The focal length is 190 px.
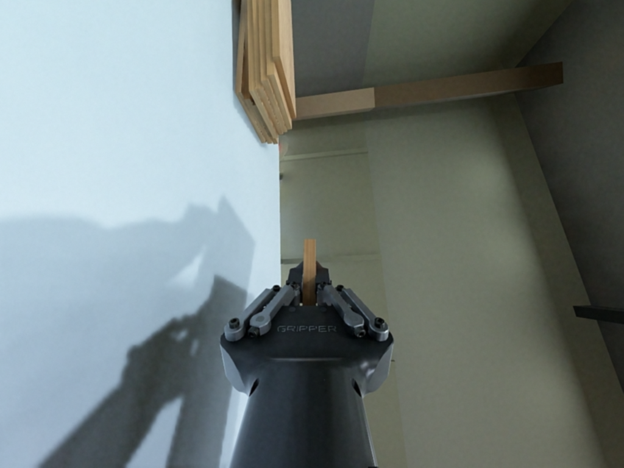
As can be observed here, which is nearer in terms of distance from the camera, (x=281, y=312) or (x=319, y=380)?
(x=319, y=380)

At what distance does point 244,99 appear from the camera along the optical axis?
0.334 meters

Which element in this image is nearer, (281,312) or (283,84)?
(281,312)

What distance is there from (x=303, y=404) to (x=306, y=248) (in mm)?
127

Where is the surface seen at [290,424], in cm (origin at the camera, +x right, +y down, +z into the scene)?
(-0.6, 5.6, 5.6)

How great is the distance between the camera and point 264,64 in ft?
0.954

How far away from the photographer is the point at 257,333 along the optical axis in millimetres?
98

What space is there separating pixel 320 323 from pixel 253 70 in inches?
14.99

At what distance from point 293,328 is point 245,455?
0.177 feet

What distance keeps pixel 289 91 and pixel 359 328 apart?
0.391m

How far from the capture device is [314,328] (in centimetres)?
10.7

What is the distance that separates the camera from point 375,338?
98 mm

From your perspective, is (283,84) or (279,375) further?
(283,84)

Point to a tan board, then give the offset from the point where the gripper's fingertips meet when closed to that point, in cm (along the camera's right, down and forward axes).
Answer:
(311,269), offset (0.2, 0.0, -4.6)

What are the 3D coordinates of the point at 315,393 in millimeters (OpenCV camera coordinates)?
(1, 54, 64)

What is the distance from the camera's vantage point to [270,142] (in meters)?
0.451

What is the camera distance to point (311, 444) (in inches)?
2.03

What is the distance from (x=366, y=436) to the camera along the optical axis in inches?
2.42
